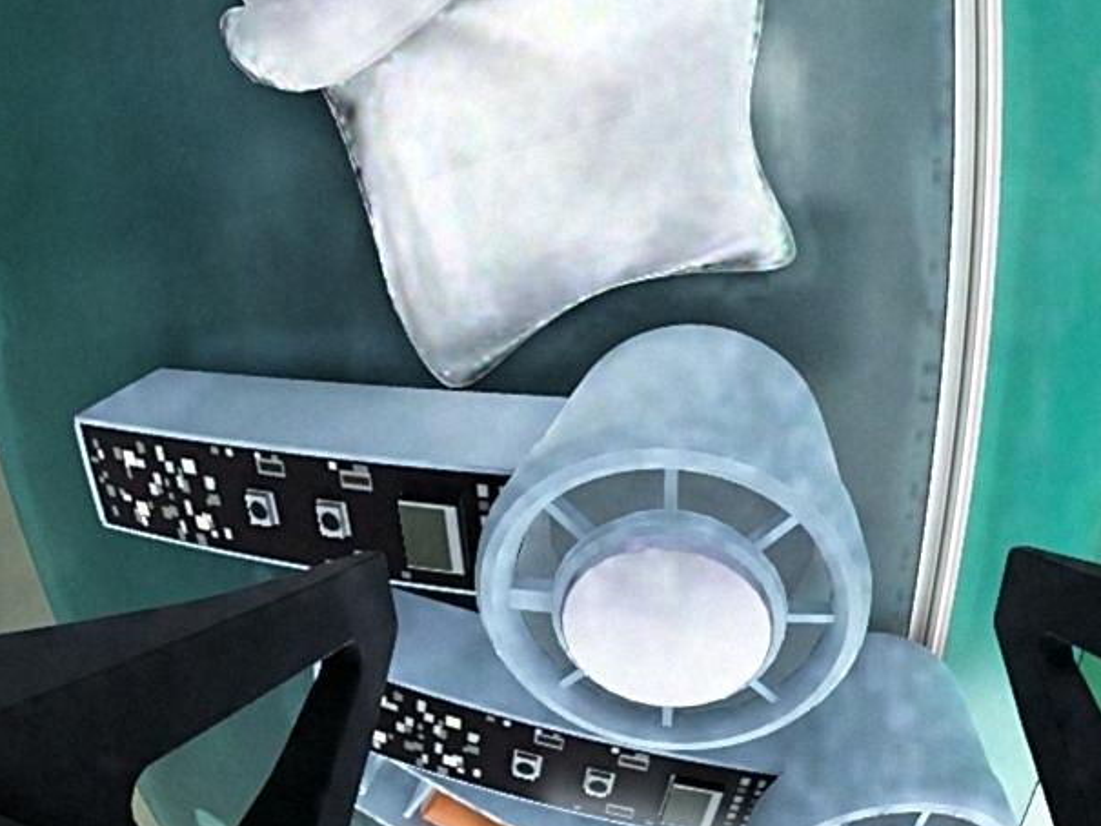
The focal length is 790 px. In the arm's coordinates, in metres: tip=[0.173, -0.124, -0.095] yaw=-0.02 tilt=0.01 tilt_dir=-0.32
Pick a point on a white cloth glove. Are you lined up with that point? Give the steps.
White cloth glove: at (595, 13)
Going straight down, the gripper lands at: (700, 586)
Offset right in the image ≈ -0.017 m
Offset up in the image ≈ 0.083 m
Image right, in the arm's axes = (cos(yaw), sin(yaw)) = (cos(-0.02), sin(-0.02)) = (1.000, -0.020)
Image up, in the arm's axes = (-sin(yaw), cos(yaw)) = (0.020, 1.000)
Move = offset right * image right + offset up * image up = -0.017 * (1.000, -0.020) + 0.083 * (0.020, 1.000) = (-0.015, 0.083) m
Goal = tip + move = (0.173, -0.124) + (-0.015, 0.083) = (0.158, -0.041) m
Length of the move = sqrt((-0.015)^2 + 0.083^2) = 0.084 m
Lined up (within 0.02 m)? 0.084 >= 0.02, so no
